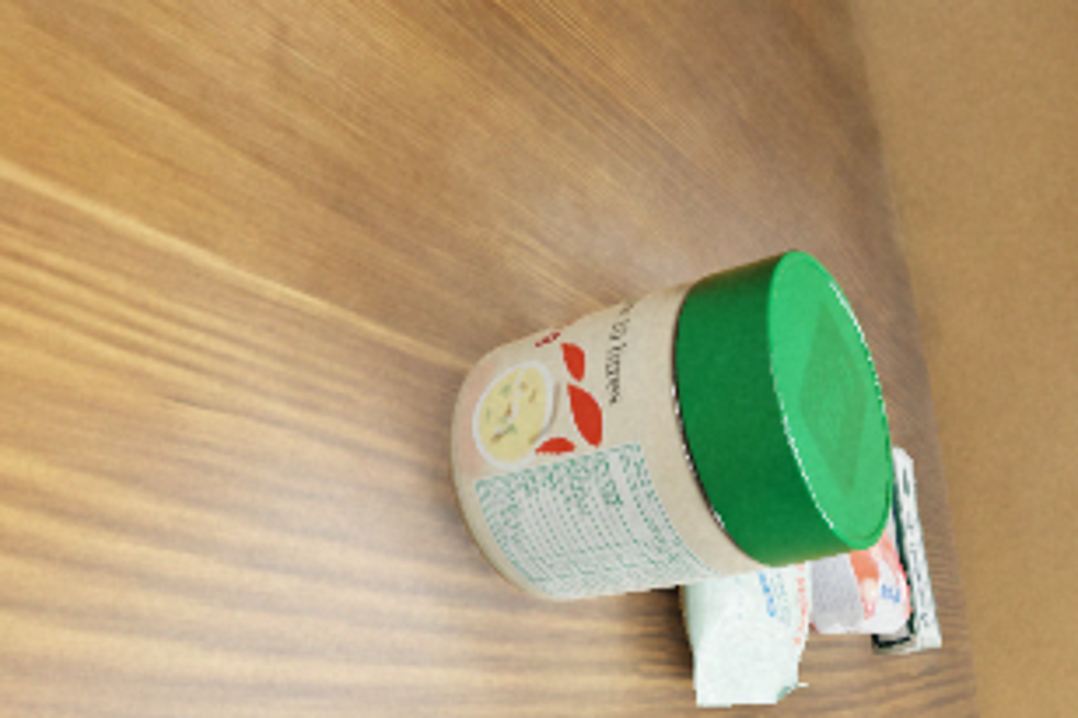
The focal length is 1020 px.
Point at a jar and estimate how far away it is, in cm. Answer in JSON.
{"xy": [586, 439], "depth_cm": 20.8}
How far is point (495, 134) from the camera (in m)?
0.286
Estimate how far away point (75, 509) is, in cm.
14.6
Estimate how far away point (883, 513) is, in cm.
22.6
